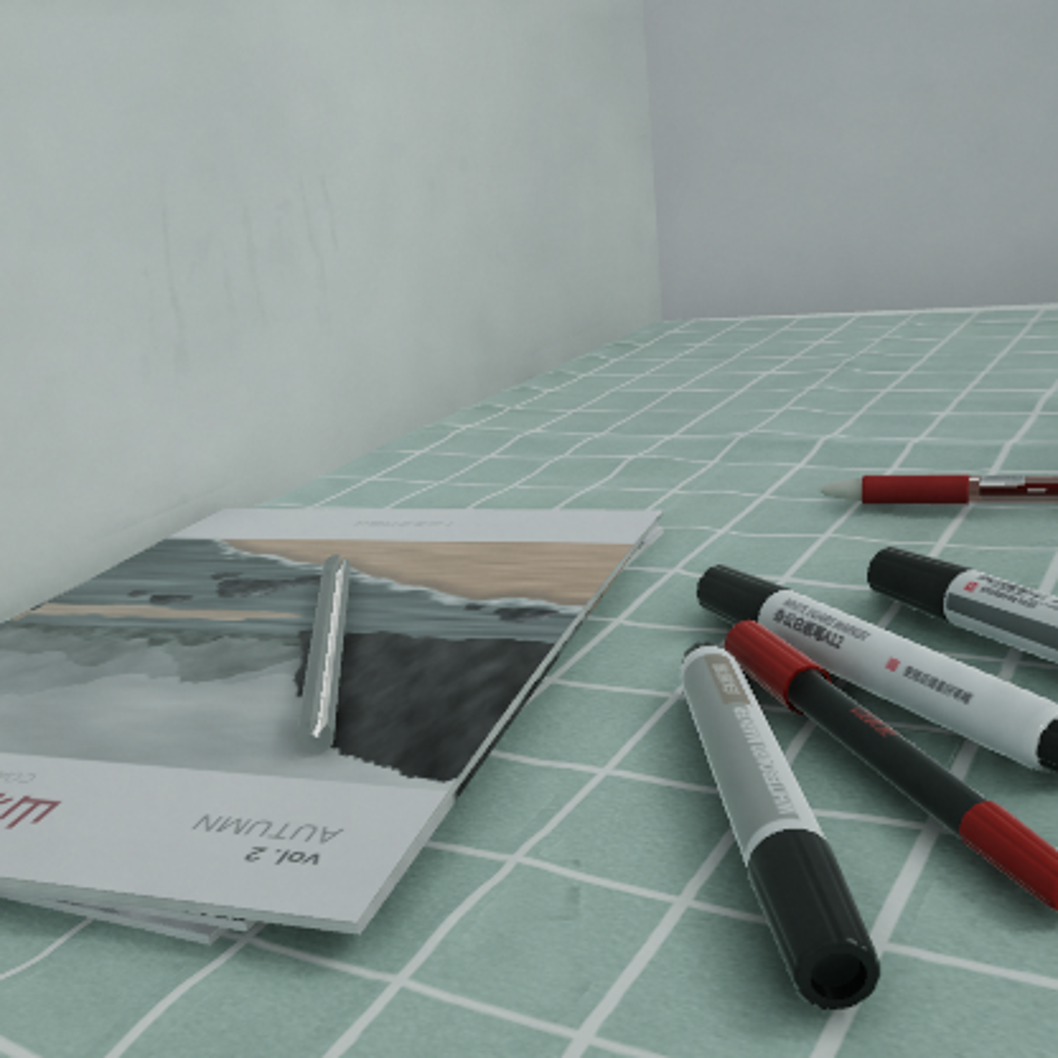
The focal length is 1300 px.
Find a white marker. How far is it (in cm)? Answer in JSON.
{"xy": [1041, 723], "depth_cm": 29.0}
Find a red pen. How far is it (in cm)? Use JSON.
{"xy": [990, 494], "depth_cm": 47.2}
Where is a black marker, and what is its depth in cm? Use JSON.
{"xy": [886, 756], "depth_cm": 29.5}
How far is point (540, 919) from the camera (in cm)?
26.7
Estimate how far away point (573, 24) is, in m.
0.84
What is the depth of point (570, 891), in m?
0.28
